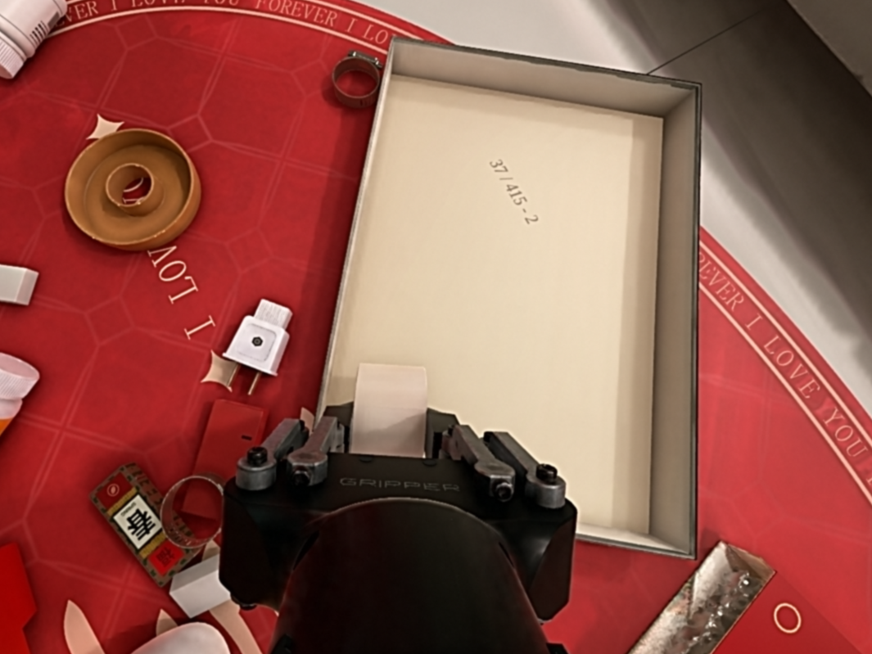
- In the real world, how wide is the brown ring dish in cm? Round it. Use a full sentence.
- The brown ring dish is approximately 8 cm in width.
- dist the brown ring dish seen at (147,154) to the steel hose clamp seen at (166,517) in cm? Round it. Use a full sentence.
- A straight line from the brown ring dish seen at (147,154) to the steel hose clamp seen at (166,517) would be 24 cm long.
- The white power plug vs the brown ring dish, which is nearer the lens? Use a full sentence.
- Between the white power plug and the brown ring dish, the one that comes first in depth is the white power plug.
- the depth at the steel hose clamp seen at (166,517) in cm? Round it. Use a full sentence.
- In camera coordinates, the steel hose clamp seen at (166,517) has a depth of 23 cm.
